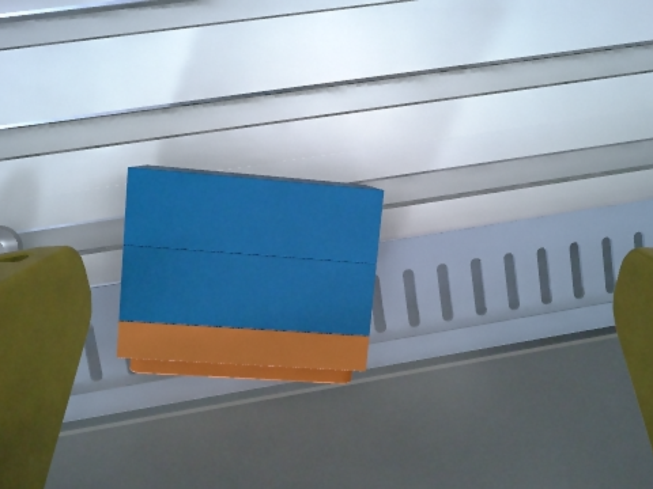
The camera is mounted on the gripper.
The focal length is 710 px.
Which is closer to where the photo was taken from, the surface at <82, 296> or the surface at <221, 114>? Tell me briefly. The surface at <82, 296> is in front.
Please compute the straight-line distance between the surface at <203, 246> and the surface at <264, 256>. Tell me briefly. It comes to 15 millimeters.
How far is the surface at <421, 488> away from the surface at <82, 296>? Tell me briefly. Somewhere around 150 millimeters.
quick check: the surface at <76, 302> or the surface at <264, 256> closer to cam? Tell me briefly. The surface at <76, 302> is nearer the lens.
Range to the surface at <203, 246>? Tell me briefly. The surface at <203, 246> sits about 178 millimeters away.
